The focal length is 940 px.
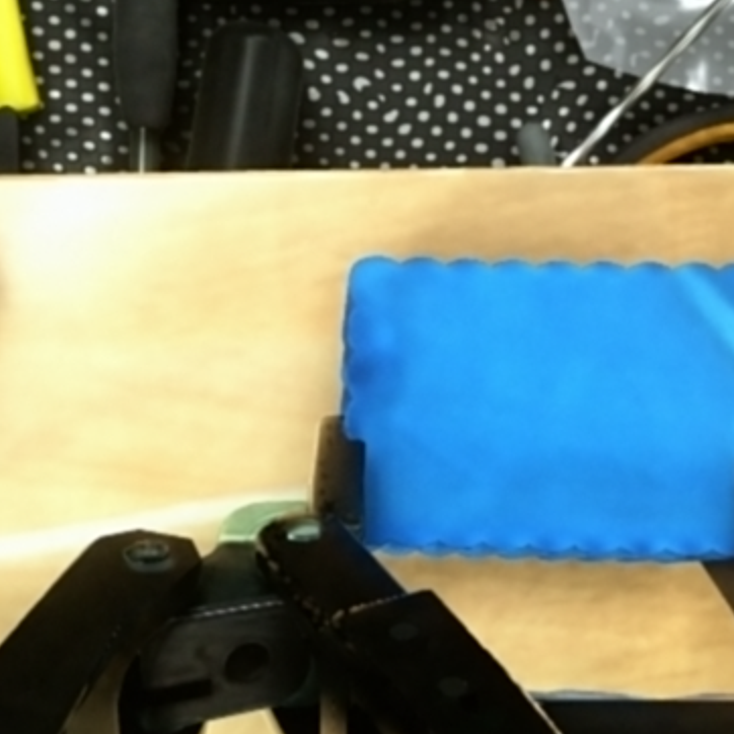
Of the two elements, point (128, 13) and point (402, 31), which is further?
point (402, 31)

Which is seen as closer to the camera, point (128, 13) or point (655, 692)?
point (655, 692)

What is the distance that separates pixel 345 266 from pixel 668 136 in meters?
0.158

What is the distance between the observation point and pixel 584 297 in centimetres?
14.7

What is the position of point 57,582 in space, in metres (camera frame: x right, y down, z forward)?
(-0.033, 0.023, 0.099)

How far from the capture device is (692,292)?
0.147 m

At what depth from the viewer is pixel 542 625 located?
177 mm

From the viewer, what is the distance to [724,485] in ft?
0.457

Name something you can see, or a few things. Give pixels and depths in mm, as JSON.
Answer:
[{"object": "blue block", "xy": [532, 380], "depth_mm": 143}]

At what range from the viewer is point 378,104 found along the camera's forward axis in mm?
307

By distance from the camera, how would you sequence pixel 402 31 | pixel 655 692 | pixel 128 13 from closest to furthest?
pixel 655 692
pixel 128 13
pixel 402 31

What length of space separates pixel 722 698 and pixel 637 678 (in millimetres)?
93

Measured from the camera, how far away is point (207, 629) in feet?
0.341

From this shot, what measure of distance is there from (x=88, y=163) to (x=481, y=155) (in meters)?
0.123

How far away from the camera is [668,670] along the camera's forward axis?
17.7 centimetres

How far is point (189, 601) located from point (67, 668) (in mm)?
20

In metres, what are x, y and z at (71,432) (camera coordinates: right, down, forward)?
(-0.056, 0.013, 0.178)

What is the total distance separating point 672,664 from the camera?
0.177m
